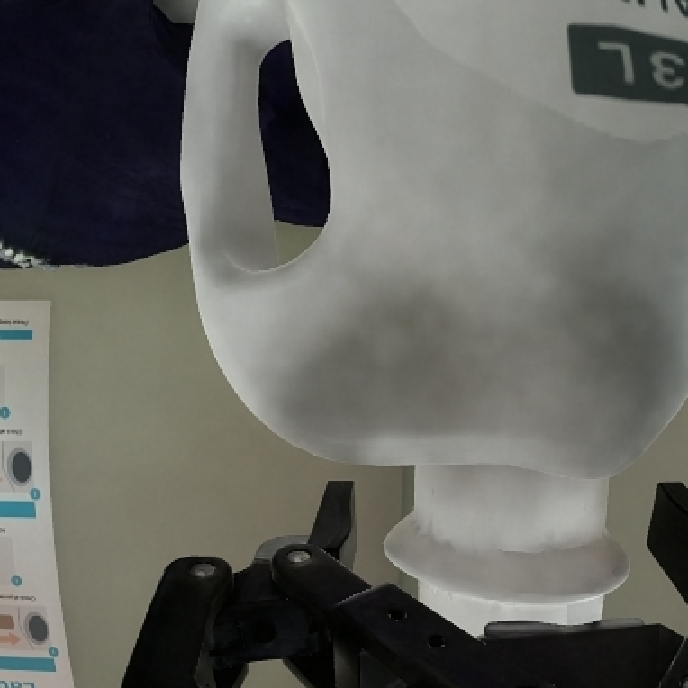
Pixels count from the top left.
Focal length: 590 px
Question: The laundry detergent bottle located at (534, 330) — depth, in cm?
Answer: 11.5

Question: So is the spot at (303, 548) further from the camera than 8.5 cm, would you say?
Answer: Yes

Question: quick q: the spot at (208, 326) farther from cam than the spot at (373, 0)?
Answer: Yes

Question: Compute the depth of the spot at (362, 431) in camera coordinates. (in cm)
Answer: 13.1

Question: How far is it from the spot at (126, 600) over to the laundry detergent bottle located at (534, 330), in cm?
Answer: 81.8

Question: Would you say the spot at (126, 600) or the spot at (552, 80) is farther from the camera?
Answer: spot at (126, 600)

